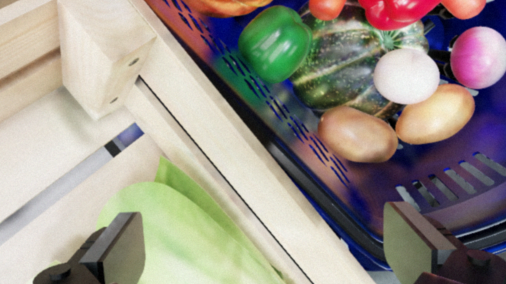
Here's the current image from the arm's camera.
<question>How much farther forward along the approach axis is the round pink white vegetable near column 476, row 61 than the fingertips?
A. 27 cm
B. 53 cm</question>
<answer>A</answer>
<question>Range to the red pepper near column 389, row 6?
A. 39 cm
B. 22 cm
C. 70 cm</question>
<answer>A</answer>
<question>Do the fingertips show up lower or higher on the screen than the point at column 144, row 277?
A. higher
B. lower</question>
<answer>A</answer>
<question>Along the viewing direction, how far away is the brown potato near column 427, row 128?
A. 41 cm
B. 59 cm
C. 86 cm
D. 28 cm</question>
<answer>A</answer>
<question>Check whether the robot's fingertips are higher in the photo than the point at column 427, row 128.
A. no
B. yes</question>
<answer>A</answer>
